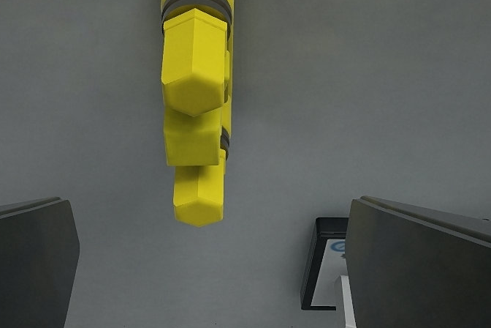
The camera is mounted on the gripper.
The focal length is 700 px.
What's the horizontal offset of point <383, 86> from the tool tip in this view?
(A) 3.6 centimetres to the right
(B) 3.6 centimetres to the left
(A) 3.6 centimetres to the right
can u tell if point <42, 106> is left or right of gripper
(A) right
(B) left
(B) left
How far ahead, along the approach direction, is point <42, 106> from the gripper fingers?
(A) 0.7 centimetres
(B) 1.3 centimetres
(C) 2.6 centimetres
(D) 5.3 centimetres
(D) 5.3 centimetres
